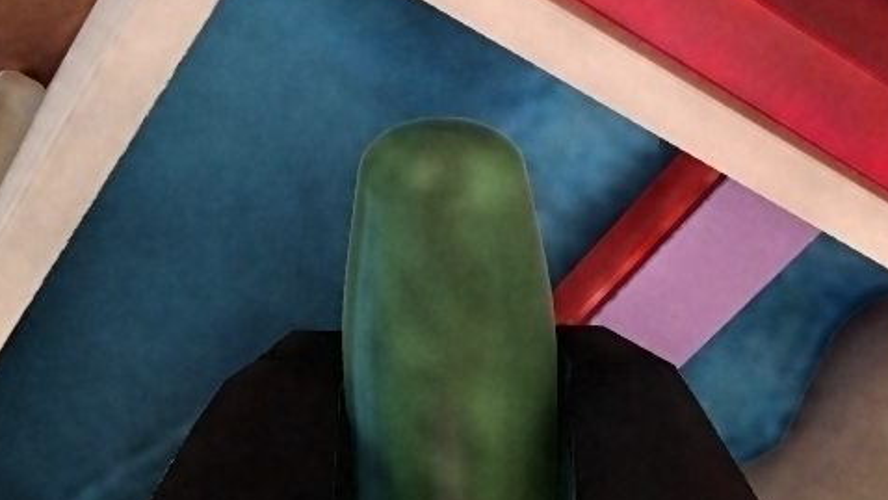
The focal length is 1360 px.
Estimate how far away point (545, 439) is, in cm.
12.3
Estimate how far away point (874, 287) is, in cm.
18.1
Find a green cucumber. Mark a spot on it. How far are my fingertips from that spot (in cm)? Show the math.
Where the fingertips would meet: pixel (456, 411), depth ≈ 14.0 cm
Green cucumber: pixel (431, 263), depth ≈ 11.2 cm
Ahead = object depth - fingertip depth = 11.2 - 14.0 = -2.8 cm
Right of the fingertips ≈ -0.1 cm
Down from the fingertips ≈ -1.8 cm
Distance = √(ahead² + right² + down²) = √((-2.8)² + (-0.1)² + (-1.8)²) = 3.3 cm
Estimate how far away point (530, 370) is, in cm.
11.8
